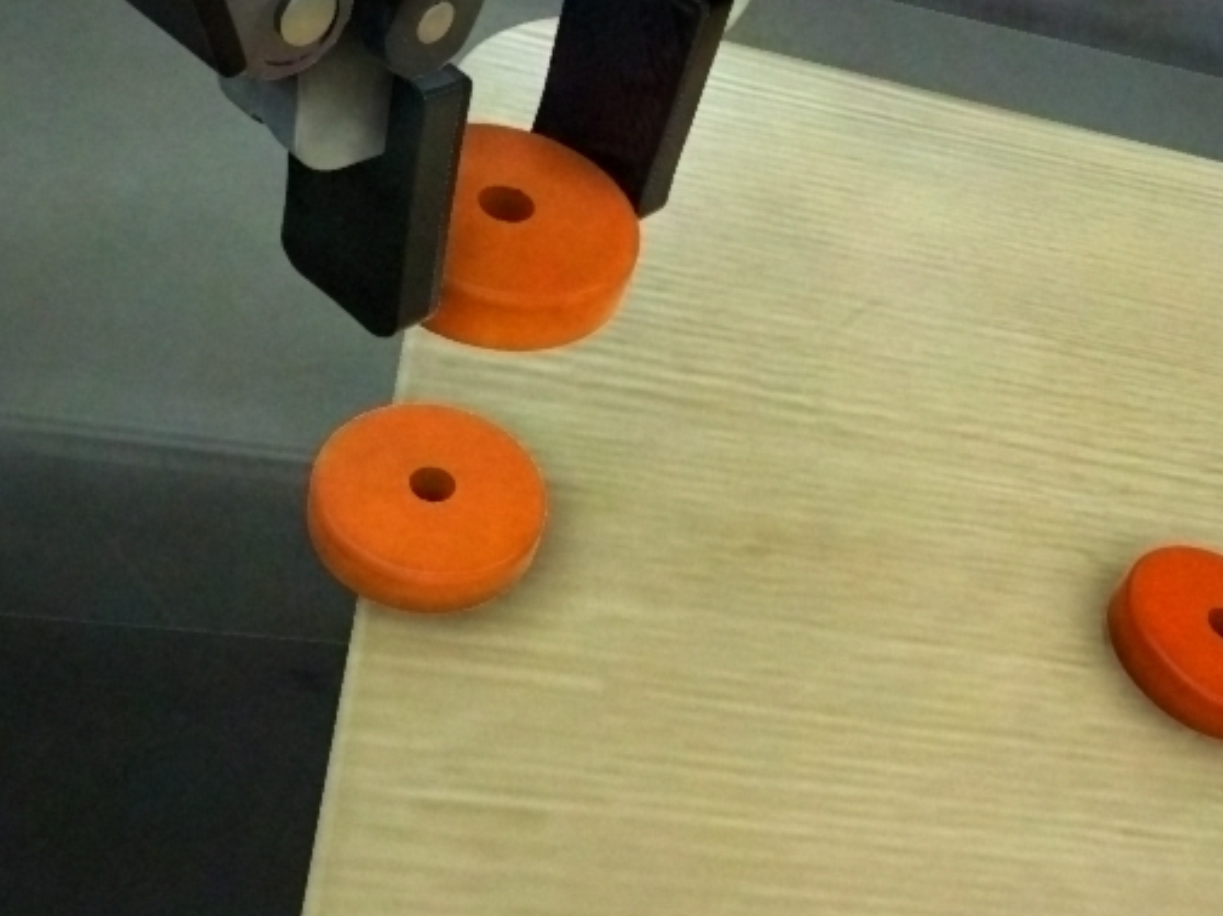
The orange ring seen at x=412, y=488 is how far from the camera? Use centimetres. Number only.
Answer:
21.4
Give your best guess for how wide the orange ring seen at x=412, y=488 is. Use centimetres. Number only.
Answer:
3.7
